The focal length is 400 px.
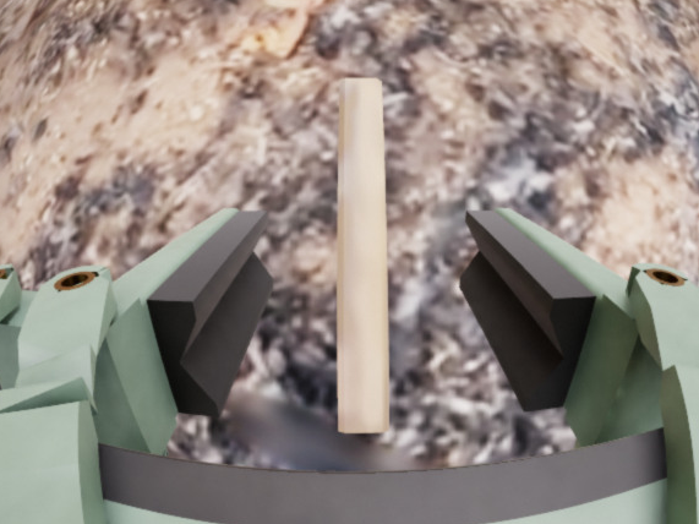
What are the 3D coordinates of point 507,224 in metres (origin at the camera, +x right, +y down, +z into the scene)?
(0.035, -0.008, 0.084)

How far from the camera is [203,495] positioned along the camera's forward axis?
0.02 m

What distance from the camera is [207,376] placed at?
59mm

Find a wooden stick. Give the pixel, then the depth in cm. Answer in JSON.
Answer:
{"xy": [358, 112], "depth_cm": 12.6}

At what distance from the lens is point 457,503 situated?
2.2cm

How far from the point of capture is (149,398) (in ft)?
0.16

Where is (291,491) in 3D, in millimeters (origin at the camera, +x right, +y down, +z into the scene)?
(-4, 15, 23)

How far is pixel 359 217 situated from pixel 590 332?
80mm

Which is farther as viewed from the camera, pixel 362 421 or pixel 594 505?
pixel 362 421

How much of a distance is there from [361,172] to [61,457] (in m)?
0.11

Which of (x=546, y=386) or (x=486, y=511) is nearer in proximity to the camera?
(x=486, y=511)

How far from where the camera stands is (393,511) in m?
0.02

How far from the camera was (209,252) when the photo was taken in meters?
0.07

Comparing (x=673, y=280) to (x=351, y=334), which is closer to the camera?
(x=673, y=280)

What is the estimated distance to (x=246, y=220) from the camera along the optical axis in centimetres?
8.8

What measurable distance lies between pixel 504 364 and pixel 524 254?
2.1 centimetres

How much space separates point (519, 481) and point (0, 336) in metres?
0.06

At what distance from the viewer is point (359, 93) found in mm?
128
